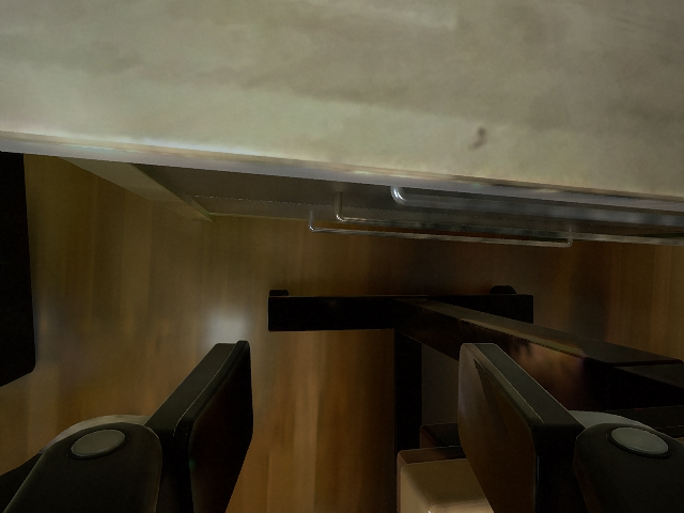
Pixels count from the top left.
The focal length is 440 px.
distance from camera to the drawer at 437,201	27.9 cm
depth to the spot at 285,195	51.7 cm
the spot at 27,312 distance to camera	91.9 cm
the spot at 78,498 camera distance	3.8 cm
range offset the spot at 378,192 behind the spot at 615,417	39.9 cm
